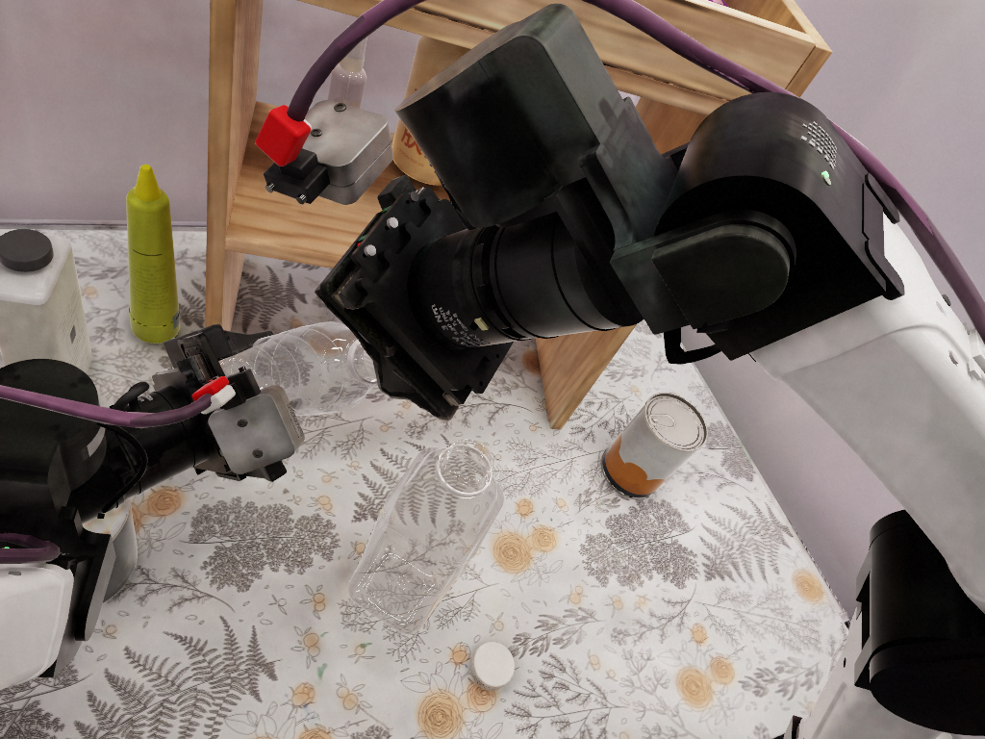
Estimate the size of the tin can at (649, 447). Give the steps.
Physical size ~ 13.1 cm
Edges: (611, 486), (692, 405)
Size in the image = sqrt((692 - 611)**2 + (486 - 405)**2) = 115 px
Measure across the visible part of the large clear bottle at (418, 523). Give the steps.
Physical size ~ 7.4 cm
Edges: (385, 501), (471, 558)
Size in the image = sqrt((471 - 385)**2 + (558 - 501)**2) = 103 px
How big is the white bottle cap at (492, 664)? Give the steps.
Physical size ~ 4.1 cm
Edges: (475, 683), (508, 649)
Size in the image = sqrt((508 - 475)**2 + (683 - 649)**2) = 47 px
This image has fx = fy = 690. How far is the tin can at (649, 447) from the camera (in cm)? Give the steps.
Depth = focal length * physical size / size in the image = 690 * 13.1 / 115 = 78.6 cm
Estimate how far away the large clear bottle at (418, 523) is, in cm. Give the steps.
Depth = focal length * physical size / size in the image = 690 * 7.4 / 103 = 49.6 cm
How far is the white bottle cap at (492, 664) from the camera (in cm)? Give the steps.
Depth = focal length * physical size / size in the image = 690 * 4.1 / 47 = 60.2 cm
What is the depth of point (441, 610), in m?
0.649
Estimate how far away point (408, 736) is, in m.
0.576
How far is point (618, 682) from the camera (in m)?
0.662
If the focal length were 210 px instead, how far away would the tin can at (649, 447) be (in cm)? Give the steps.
Depth = focal length * physical size / size in the image = 210 * 13.1 / 115 = 23.9 cm
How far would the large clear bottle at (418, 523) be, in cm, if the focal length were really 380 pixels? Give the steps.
Depth = focal length * physical size / size in the image = 380 * 7.4 / 103 = 27.3 cm
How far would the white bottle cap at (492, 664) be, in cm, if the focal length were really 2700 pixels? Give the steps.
Depth = focal length * physical size / size in the image = 2700 * 4.1 / 47 = 235.5 cm
